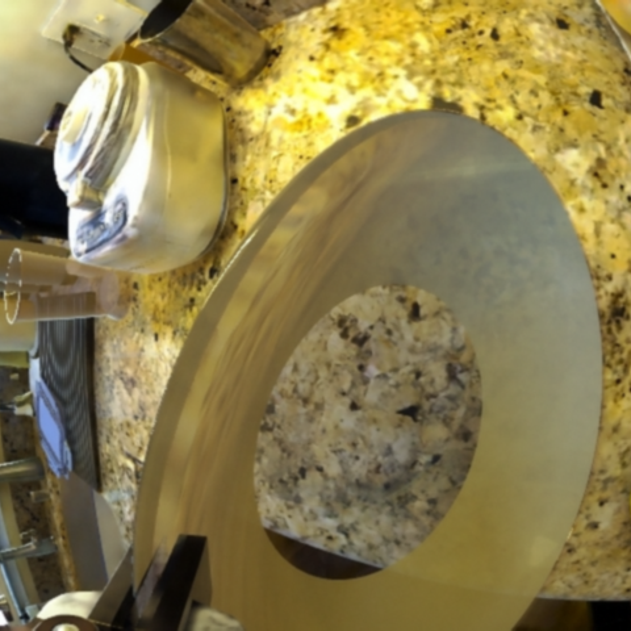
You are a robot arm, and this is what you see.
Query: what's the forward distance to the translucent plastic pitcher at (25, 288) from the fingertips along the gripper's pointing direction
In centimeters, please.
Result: It's 30.8 centimeters.
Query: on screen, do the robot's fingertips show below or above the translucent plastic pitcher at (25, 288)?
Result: The robot's fingertips appear below the translucent plastic pitcher at (25, 288) in the image.
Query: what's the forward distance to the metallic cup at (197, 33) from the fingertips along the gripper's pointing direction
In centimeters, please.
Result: It's 20.4 centimeters.
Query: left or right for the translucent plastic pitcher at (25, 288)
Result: Left, judging by the image.
